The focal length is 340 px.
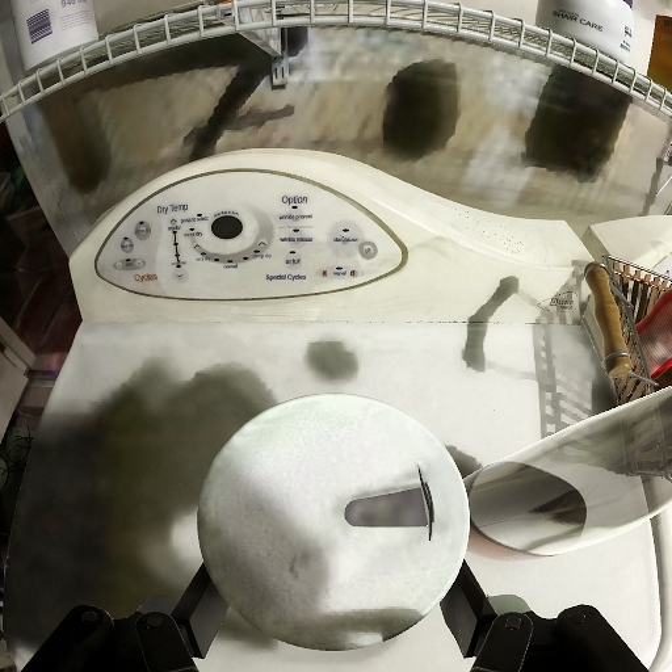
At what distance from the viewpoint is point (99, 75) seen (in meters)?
0.351

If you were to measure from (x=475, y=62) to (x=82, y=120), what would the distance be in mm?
700

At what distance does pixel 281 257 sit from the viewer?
32.9 cm

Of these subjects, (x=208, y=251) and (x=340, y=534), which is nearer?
(x=340, y=534)

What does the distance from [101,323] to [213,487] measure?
0.376 m

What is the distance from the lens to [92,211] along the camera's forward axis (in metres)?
0.567

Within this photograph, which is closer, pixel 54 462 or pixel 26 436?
pixel 54 462

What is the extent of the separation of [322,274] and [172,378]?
18.8cm

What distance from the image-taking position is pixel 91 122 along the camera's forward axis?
16.38 inches

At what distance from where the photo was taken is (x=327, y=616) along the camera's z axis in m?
0.070

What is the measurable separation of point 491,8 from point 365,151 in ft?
1.154

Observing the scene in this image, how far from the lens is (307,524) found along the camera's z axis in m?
0.088

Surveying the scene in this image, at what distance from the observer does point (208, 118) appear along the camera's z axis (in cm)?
46.3

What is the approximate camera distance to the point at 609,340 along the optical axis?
18.6cm

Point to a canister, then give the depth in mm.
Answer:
[332, 558], 81 mm

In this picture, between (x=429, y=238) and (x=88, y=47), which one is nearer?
(x=88, y=47)

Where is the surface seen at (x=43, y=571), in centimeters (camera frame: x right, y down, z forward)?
(-28.0, 22.6, 17.8)

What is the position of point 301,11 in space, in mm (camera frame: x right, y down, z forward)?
(-51, -479, 332)

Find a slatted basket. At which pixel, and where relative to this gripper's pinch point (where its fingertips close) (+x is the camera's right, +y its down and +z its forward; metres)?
[616, 356], offset (0.191, -0.075, 0.062)
